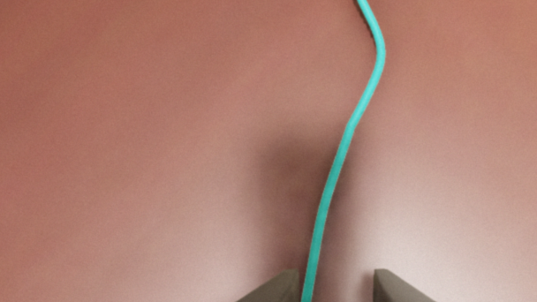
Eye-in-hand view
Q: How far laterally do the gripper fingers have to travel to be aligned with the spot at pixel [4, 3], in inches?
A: Left by 3.6 in
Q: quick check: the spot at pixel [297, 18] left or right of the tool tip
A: Left
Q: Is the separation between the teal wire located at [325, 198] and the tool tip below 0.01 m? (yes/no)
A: No
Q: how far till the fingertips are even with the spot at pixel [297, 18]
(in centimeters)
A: 6.2 cm
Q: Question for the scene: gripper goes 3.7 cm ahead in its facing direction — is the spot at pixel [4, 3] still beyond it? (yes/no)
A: Yes
